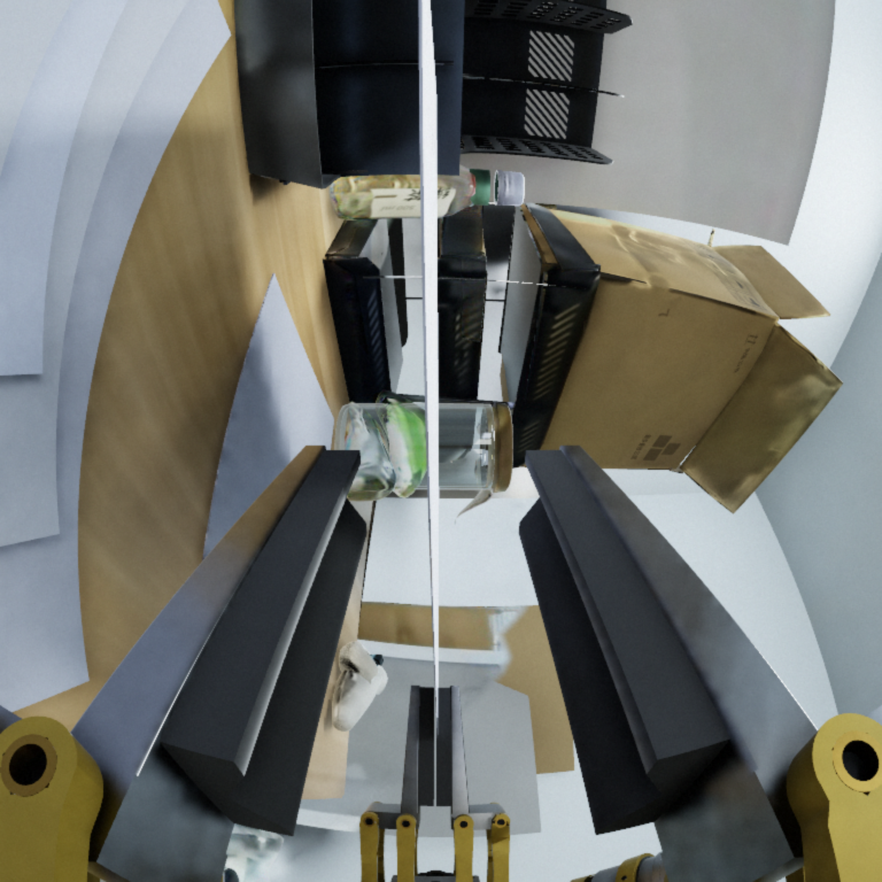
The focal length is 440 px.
[INFO] the white game controller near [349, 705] lateral offset from the fingertips (centimeters; count right as positive): -9.3
[INFO] L/R of point [169, 206] w.r.t. gripper: left
[INFO] gripper approach distance the white game controller (centimeters): 17.6
[INFO] tip-to-point [358, 168] offset (centimeters; count right and down and forward as positive): (-5.6, -12.7, 22.1)
[INFO] Euclidean distance to point [455, 16] from fingertips (centimeters): 28.2
[INFO] Cam view up-or-down from the tool axis for the white game controller: down
